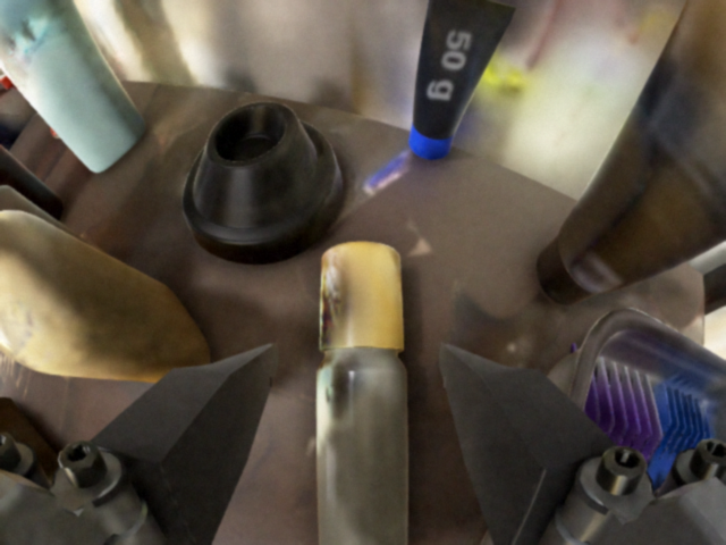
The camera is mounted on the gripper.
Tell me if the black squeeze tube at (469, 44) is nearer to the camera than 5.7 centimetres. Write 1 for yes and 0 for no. 0
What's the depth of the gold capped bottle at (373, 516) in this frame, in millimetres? About 86 millimetres.
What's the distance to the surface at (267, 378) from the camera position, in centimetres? About 7.7 centimetres.
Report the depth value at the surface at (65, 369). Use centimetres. About 5.7 centimetres.
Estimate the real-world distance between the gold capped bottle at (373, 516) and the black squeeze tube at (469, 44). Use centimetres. About 16.7 centimetres.
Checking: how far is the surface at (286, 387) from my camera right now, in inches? About 5.1 inches.
